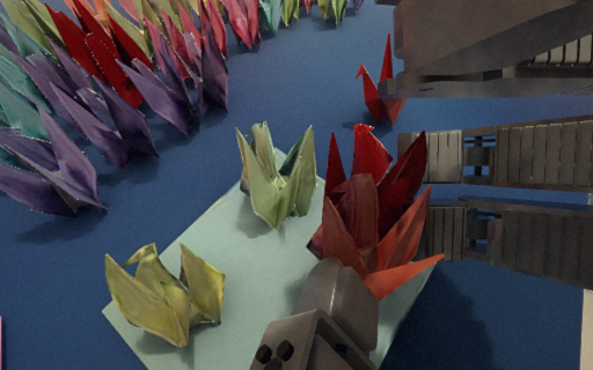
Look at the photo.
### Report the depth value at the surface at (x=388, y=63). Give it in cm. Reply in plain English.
Seen from the camera, the surface at (x=388, y=63) lies at a depth of 20.9 cm.

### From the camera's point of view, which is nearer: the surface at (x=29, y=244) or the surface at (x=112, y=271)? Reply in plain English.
Weighing the surface at (x=29, y=244) against the surface at (x=112, y=271) for camera distance, the nearer is the surface at (x=112, y=271).

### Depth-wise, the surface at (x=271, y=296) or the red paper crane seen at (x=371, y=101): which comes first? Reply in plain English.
Checking the surface at (x=271, y=296) against the red paper crane seen at (x=371, y=101), the one with less depth is the surface at (x=271, y=296).

